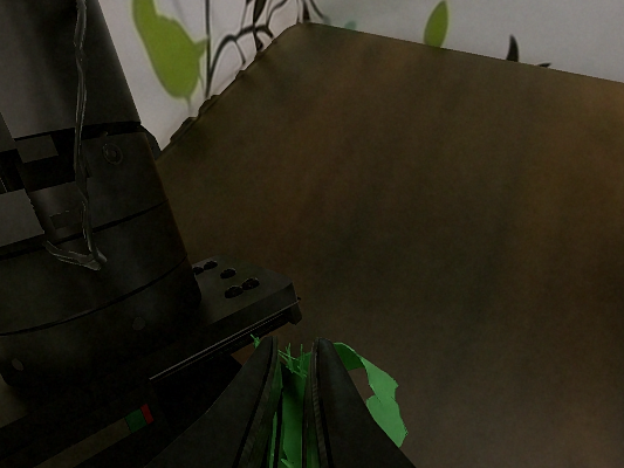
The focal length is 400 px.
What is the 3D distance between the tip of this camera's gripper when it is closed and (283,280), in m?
0.032

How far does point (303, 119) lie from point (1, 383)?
291 millimetres

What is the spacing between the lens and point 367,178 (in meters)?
0.304

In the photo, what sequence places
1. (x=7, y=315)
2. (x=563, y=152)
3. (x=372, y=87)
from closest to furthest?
(x=7, y=315)
(x=563, y=152)
(x=372, y=87)

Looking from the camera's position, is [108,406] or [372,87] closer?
[108,406]

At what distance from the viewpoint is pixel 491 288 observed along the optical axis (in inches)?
9.64

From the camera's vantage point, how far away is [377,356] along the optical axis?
22.2cm

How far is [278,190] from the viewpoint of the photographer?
0.983ft

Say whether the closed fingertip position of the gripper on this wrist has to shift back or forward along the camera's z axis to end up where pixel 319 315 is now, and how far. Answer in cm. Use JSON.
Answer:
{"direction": "forward", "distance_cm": 14.1}

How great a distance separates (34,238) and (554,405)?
0.236 meters

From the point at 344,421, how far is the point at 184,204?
25.9 cm

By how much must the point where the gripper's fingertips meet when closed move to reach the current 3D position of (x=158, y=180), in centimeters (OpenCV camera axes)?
(-4.0, -4.7, 1.7)

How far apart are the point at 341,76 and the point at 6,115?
13.46 inches

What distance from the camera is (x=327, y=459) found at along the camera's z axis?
0.053m

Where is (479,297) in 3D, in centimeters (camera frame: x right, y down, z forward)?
(10.2, 3.9, 24.1)

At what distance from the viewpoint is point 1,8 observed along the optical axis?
0.080m

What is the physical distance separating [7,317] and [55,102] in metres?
0.051

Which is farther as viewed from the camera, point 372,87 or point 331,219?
point 372,87

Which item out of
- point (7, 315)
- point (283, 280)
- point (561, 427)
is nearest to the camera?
point (7, 315)

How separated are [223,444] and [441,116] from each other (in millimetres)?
342

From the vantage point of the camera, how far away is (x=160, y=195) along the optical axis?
11.3cm

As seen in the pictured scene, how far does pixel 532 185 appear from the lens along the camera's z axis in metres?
0.294

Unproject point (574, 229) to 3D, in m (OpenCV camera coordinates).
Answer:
(0.177, -0.003, 0.269)

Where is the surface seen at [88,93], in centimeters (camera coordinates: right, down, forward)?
(-5.3, -3.3, 9.3)

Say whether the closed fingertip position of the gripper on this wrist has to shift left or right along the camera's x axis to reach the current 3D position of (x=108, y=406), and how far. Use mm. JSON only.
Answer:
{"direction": "left", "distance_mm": 43}

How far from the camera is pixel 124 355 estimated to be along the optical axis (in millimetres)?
99
